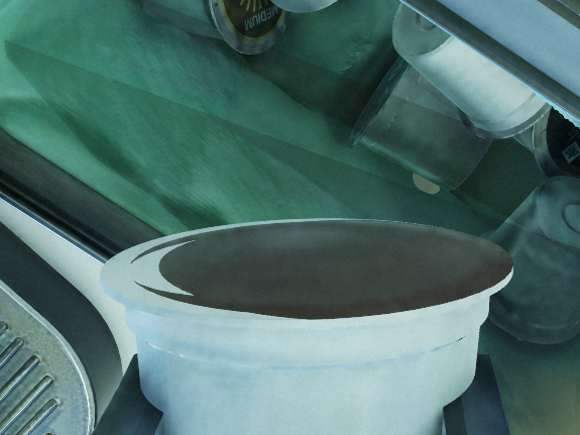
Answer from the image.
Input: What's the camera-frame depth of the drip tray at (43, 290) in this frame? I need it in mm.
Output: The drip tray at (43, 290) sits about 582 mm away.
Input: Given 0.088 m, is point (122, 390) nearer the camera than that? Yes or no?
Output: No.
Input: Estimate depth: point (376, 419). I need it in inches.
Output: It's about 5.1 in away.
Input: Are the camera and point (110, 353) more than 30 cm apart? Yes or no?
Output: Yes.
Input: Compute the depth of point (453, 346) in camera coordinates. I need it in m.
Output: Looks like 0.135 m.
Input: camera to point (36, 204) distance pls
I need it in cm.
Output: Depth: 34.1 cm.
